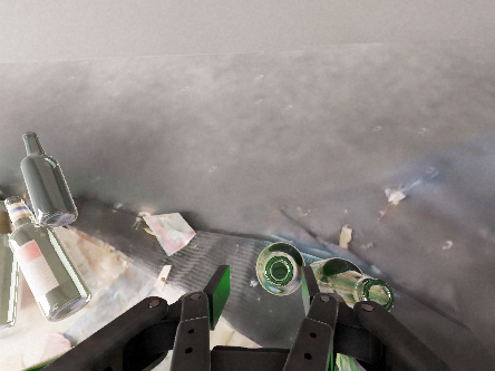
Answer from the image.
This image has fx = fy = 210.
How far off is the green glass bottle seen at (285, 259) from the hand's fingertips? Reply in plain English.
Distance from the fingertips to the green glass bottle seen at (285, 259): 4.0 centimeters.

From fingertips to the point at (167, 243), what's the distance? Answer in a sentence.
The point at (167, 243) is located 37.6 centimeters from the end effector's fingertips.

